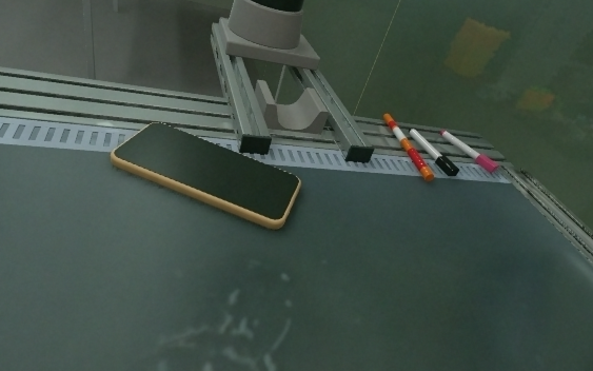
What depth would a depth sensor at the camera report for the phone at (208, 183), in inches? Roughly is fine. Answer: 12 inches
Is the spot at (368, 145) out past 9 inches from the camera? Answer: yes
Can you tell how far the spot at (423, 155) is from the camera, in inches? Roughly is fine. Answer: 19 inches
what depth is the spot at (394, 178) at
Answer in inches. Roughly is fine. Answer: 17 inches
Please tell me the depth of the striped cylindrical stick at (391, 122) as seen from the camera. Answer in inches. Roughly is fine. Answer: 20 inches
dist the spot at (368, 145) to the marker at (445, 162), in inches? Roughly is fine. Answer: 4 inches
